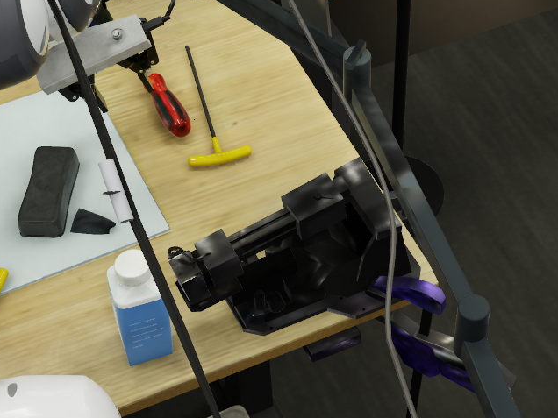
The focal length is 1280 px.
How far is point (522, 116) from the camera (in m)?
2.738
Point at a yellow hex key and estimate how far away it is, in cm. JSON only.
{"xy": [235, 155], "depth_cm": 162.7}
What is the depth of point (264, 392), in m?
2.181
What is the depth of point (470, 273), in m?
2.461
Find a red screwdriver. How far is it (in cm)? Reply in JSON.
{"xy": [165, 109], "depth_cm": 165.3}
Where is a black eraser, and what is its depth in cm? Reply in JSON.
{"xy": [37, 216], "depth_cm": 153.2}
